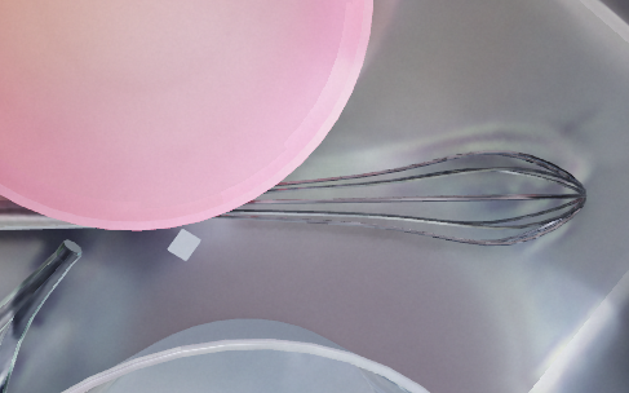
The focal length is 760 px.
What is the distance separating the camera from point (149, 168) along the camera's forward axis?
1.119 feet

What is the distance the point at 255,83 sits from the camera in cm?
34.3

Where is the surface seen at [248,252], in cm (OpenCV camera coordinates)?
(-3.3, 2.8, 38.3)

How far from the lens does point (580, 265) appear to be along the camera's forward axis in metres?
0.418

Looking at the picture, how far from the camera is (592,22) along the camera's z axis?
371 millimetres

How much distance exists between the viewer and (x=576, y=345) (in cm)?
42.6

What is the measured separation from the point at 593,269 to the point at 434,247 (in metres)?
0.093

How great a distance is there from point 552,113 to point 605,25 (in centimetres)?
5.0

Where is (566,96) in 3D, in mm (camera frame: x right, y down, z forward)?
(128, -51, 383)

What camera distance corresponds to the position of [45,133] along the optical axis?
33.0cm

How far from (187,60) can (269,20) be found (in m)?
0.041

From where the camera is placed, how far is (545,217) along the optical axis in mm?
405

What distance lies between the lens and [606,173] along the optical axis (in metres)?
0.402

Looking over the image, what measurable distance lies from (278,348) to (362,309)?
0.142 meters
